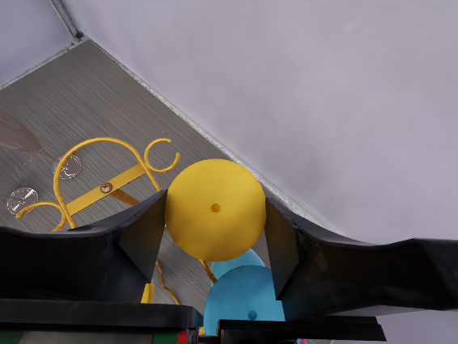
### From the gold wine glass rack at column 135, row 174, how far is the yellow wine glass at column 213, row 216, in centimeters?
Just about 9.0 cm.

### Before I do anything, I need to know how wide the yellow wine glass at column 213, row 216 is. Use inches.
2.9 in or so.

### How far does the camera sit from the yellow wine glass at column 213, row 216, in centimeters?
Approximately 14.5 cm.

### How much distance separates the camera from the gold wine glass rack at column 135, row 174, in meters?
About 0.181 m from the camera.

